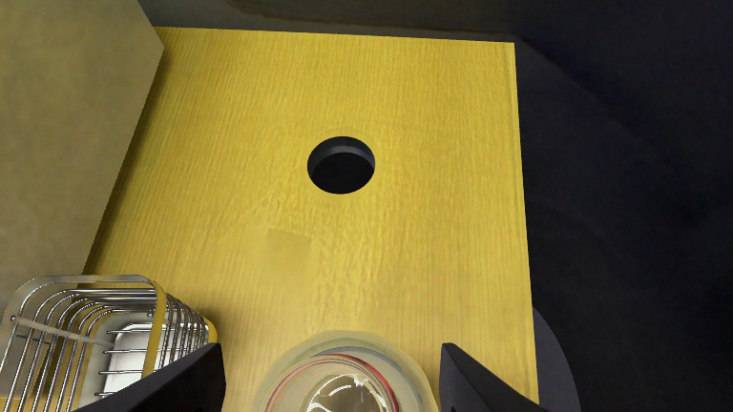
how much to nudge the hand left or right for the spot at pixel column 42, row 194
Give it in millimeters. Number only. Use signs: + is right.
Answer: -192
Does the TCP fall short of the silver wire utensil basket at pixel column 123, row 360 after 240mm along its heading?
Answer: no
From the fingertips, how far forward (along the gripper axis) is the spot at pixel column 119, row 339 in millimeters? Number only.
Answer: 174
